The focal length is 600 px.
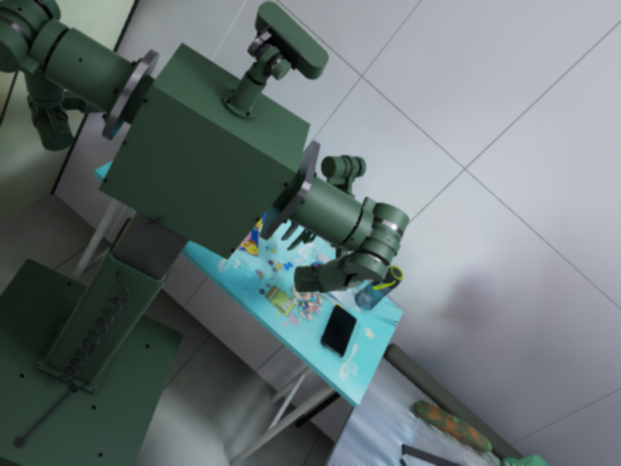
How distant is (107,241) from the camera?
2463 millimetres

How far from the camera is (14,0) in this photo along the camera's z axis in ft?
3.509

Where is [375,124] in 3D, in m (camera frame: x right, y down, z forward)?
(0.187, -0.314, 1.755)

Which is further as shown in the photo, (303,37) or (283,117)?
(283,117)

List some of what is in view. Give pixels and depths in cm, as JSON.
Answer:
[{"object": "black phone", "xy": [337, 343], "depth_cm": 174.8}]

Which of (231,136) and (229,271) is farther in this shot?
(229,271)

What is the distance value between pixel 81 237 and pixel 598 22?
1936 millimetres

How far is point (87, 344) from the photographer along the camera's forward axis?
1.584m

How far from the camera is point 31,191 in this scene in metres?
2.296

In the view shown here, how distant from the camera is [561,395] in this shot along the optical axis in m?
1.930

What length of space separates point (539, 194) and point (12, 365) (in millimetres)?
1510

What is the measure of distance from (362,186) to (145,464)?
1.160 m

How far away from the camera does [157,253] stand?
133.7 cm

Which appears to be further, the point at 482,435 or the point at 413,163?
the point at 482,435

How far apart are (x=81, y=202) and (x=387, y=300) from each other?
1.289 metres

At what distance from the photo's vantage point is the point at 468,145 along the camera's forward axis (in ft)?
5.482

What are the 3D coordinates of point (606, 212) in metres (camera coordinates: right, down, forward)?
(0.786, -0.055, 1.603)

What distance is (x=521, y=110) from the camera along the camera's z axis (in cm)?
157.0
